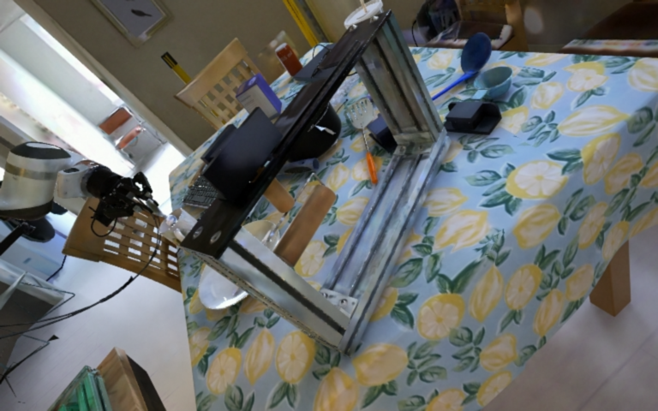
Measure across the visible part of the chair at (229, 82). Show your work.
True size ≈ 37.9 cm
Edge pixels: (197, 112), (252, 61)
Size in the image = √((252 − 197)² + (112 − 61)²) = 75 px
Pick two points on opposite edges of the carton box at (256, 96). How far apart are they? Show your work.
True size ≈ 16.2 cm
Edge pixels: (245, 82), (273, 119)
Size in the image = √((273 − 245)² + (119 − 82)²) = 46 px
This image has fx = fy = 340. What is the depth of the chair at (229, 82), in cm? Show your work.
Depth = focal length × true size / size in the image = 340 × 37.9 / 75 = 171.8 cm
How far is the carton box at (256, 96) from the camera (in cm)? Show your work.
Depth = focal length × true size / size in the image = 340 × 16.2 / 46 = 119.7 cm
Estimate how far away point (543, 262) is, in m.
0.525
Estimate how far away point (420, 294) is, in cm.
48.3
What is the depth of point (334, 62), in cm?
48.0
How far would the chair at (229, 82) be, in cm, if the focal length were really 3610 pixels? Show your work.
Depth = focal length × true size / size in the image = 3610 × 37.9 / 75 = 1824.3 cm
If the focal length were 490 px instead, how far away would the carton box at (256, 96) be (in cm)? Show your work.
Depth = focal length × true size / size in the image = 490 × 16.2 / 46 = 172.6 cm
